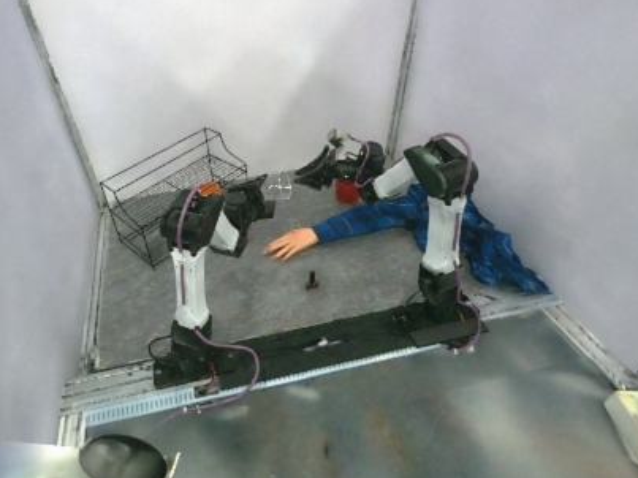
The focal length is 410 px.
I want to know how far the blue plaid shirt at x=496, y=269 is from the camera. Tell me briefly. 119.6 cm, roughly.
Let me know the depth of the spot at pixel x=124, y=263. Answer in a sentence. It's 118.8 cm away.
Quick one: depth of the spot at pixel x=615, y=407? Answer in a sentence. The camera is 97.7 cm from the spot at pixel x=615, y=407.
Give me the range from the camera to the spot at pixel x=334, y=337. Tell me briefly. Close to 106.6 cm.
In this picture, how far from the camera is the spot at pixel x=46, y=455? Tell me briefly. Somewhere near 46.1 cm.
